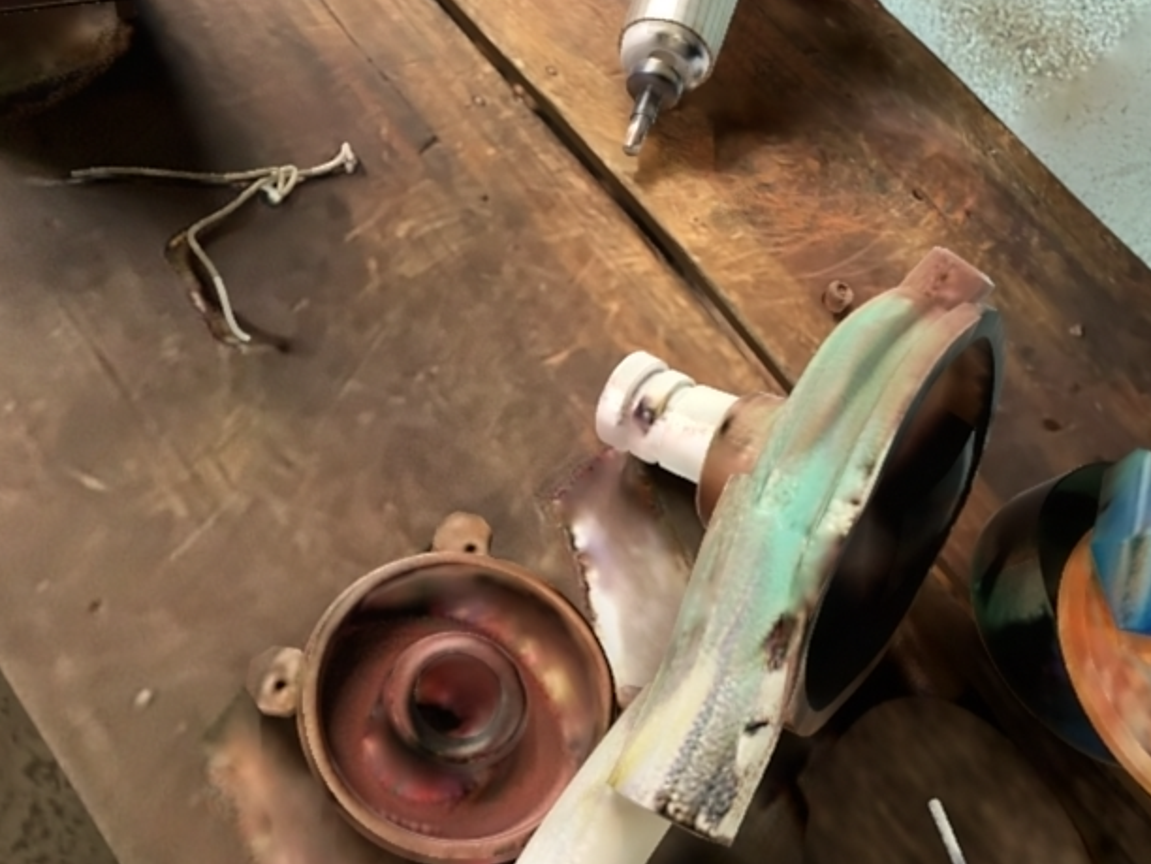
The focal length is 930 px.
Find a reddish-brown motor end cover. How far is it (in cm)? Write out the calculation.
Pixel: (427, 720)
Edges: (340, 814), (566, 596)
Size in pixels = sqrt((566 - 340)**2 + (814 - 596)**2) = 314 px
Real size ~ 13.2 cm
Depth = focal length * real size / size in pixels = 930 * 13.2 / 314 = 39.1 cm
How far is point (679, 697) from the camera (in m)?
0.33
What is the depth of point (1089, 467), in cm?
50.9
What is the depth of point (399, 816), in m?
0.39
